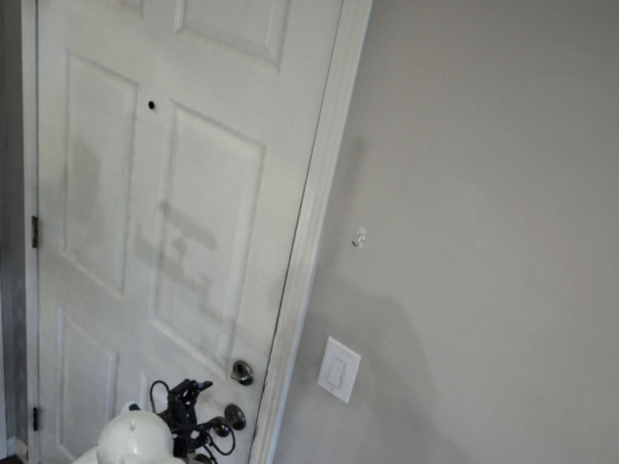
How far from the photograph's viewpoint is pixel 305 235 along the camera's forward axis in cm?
124.8

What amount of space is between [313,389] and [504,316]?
0.486 m

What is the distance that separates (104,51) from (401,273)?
35.18 inches

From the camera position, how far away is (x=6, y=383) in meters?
2.308

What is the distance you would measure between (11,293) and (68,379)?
358 millimetres

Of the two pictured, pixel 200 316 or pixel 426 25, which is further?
pixel 200 316

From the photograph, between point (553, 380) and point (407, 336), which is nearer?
point (553, 380)

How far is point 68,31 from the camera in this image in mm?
1578

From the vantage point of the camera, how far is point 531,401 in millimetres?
1053

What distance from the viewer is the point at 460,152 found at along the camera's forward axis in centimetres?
101.6

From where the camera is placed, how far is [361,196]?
1.155 meters

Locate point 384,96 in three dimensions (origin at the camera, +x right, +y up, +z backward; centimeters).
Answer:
(12.5, 22.6, -107.3)

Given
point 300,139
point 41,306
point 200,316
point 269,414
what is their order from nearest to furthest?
point 300,139
point 269,414
point 200,316
point 41,306

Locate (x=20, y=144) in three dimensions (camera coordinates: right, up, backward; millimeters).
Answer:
(-839, 253, -1864)

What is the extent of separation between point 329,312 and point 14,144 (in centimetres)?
116.8

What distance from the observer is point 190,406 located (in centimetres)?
137.6

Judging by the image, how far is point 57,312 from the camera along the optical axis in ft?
6.528
